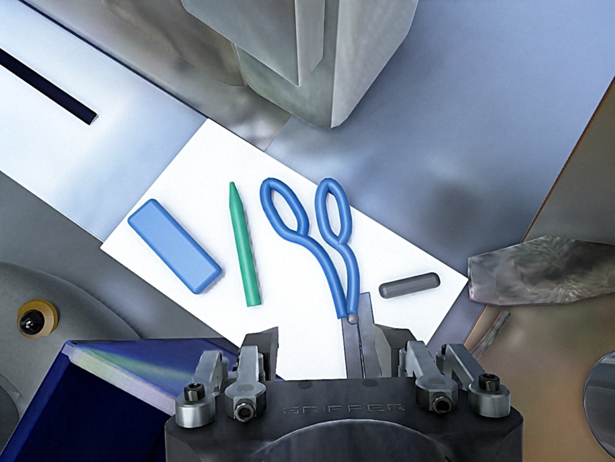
- Need the closer of the black strip at x=49, y=90 and the green pen at x=241, y=241 to the camera. Tell me briefly.
- Looks like the green pen.
- I'd like the distance from the camera to the blue handled scissors at x=356, y=313. Measure in metres. Tell me briefly.
- 0.257 meters from the camera.
- Tell me whether the spot at x=124, y=222 is closer to the camera than the spot at x=412, y=400.
- No.
- Looking at this photo, what's the depth of the dark grey rod at x=402, y=287 (metres)? Answer in a sentence.
- The dark grey rod at x=402, y=287 sits about 0.258 meters away.
- How much is the distance from the black strip at x=49, y=90 to the dark grey rod at x=402, y=287 (metres)? Tell me briefly.
- Around 0.280 meters.
- What's the as-the-crow-flies distance from the blue handled scissors at x=356, y=313 to the green pen at x=241, y=241 (metres)? Tell me briefly.
- About 0.082 meters.
